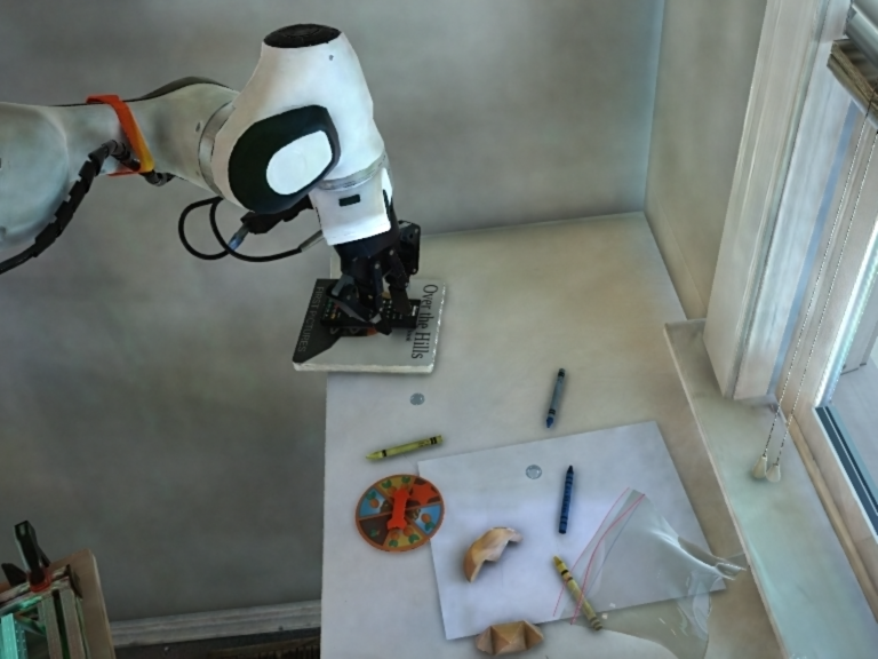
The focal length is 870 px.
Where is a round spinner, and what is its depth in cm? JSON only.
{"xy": [407, 511], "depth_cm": 94.7}
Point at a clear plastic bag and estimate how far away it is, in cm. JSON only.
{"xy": [628, 570], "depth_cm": 81.8}
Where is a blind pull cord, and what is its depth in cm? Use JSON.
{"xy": [757, 473], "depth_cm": 84.8}
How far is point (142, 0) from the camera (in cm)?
101.5
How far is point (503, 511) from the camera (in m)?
0.94
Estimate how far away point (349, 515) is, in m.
0.95
